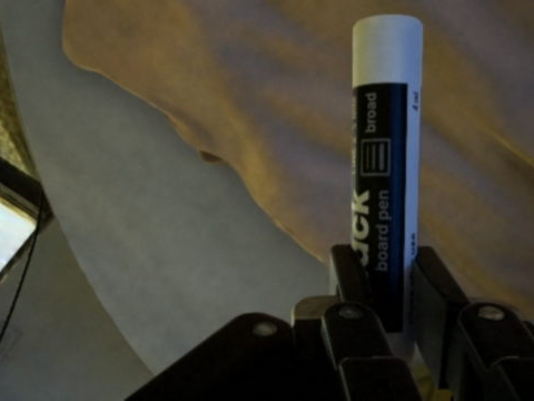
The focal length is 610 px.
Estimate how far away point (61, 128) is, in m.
0.358
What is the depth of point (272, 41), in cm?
24.3
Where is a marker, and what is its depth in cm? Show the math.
Pixel: (378, 146)
Endpoints: (351, 189), (419, 190)
Size in the image = √((419 - 351)² + (190 - 189)²) = 68 px
Actual size ≈ 1.8 cm
Distance = focal length × actual size / size in the image = 610 × 1.8 / 68 = 16.1 cm
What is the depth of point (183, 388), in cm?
10.1
